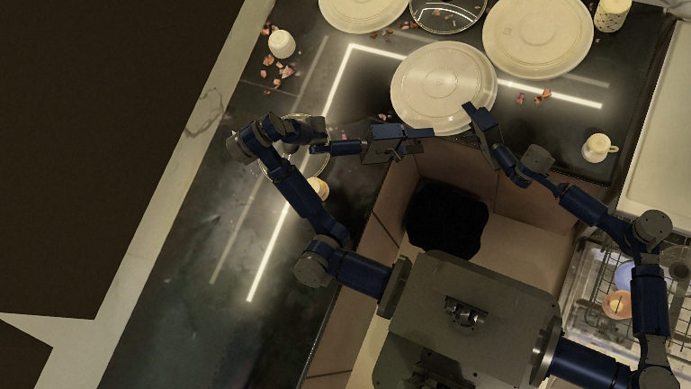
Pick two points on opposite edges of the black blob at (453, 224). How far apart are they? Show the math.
Real span ≈ 29.4 cm
Edges: (410, 211), (482, 233)
Apparent span = sqrt((482 - 410)^2 + (233 - 211)^2) = 75 px
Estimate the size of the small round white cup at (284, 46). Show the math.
Real span ≈ 8.7 cm
Edges: (270, 36), (293, 52)
Apparent span = sqrt((293 - 270)^2 + (52 - 36)^2) = 28 px
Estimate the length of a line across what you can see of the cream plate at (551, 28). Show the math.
Real span ≈ 30.8 cm
Edges: (482, 40), (592, 40)
Apparent span = 592 - 482 = 110 px
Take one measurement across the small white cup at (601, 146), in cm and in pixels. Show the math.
Real span ≈ 8.1 cm
Edges: (587, 160), (609, 139)
Apparent span = sqrt((609 - 587)^2 + (160 - 139)^2) = 30 px
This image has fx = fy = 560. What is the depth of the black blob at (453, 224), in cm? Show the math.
Distance = focal length * real span / apparent span = 560 * 29.4 / 75 = 219.5 cm
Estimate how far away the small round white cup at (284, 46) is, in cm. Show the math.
Distance = focal length * real span / apparent span = 560 * 8.7 / 28 = 174.0 cm
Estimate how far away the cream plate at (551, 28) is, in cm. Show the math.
Distance = focal length * real span / apparent span = 560 * 30.8 / 110 = 156.8 cm
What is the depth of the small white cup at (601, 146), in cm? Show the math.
Distance = focal length * real span / apparent span = 560 * 8.1 / 30 = 151.2 cm
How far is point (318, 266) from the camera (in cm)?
127.5
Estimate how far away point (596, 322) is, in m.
2.010
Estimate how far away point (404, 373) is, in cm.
193.3
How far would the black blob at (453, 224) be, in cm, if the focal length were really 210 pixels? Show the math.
Distance = focal length * real span / apparent span = 210 * 29.4 / 75 = 82.3 cm
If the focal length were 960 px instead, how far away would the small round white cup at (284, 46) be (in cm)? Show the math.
Distance = focal length * real span / apparent span = 960 * 8.7 / 28 = 298.3 cm
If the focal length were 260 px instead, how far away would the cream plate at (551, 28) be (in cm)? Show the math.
Distance = focal length * real span / apparent span = 260 * 30.8 / 110 = 72.8 cm
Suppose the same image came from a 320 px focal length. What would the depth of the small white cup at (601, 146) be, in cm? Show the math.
Distance = focal length * real span / apparent span = 320 * 8.1 / 30 = 86.4 cm
